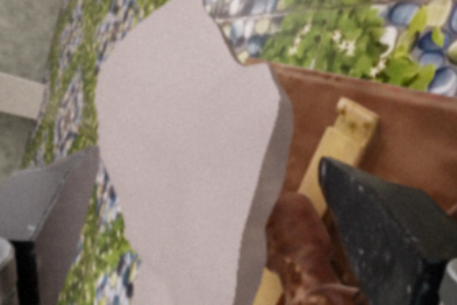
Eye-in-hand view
Which do the jaws come closer to, the flat grey sheet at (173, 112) or the spot at (388, 150)? flat grey sheet
After a 11 centimeters push forward along its pointing axis, is the end effector still shy of the spot at (310, 101)? No.
How far should you strafe to line up with the spot at (310, 101)? In centimetres, please. No need to be exact. Leave out the unit. Positive means left. -5
